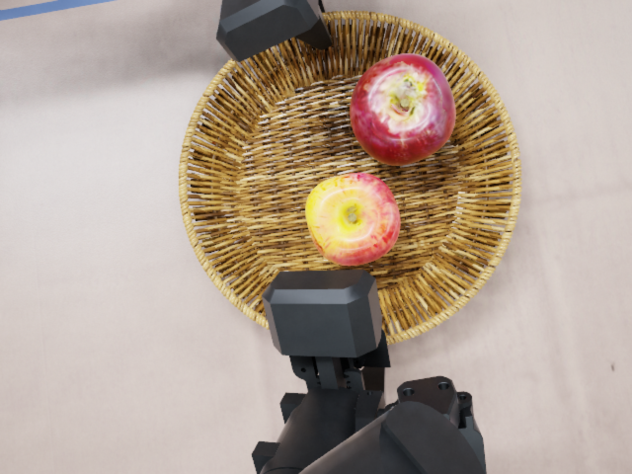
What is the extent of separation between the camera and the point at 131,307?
501mm

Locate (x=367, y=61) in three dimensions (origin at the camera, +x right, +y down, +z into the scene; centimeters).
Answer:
(4.1, -14.0, 49.1)

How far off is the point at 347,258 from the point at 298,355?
0.093 metres

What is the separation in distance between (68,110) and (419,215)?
0.307 m

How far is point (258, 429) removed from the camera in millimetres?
486

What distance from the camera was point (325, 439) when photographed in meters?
0.316

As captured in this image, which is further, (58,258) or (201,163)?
(58,258)

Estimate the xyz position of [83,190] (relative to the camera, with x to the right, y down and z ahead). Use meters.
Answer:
(-0.194, -0.039, 0.514)

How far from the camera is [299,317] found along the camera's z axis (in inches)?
12.99

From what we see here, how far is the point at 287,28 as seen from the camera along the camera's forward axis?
36.5 centimetres

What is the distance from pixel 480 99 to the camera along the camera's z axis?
461mm

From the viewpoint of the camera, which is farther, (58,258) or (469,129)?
(58,258)

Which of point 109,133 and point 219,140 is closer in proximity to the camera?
point 219,140

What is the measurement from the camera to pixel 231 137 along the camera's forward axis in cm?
49.1

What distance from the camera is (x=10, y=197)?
516 mm

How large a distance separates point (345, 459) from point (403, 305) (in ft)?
0.772

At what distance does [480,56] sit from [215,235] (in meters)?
0.262
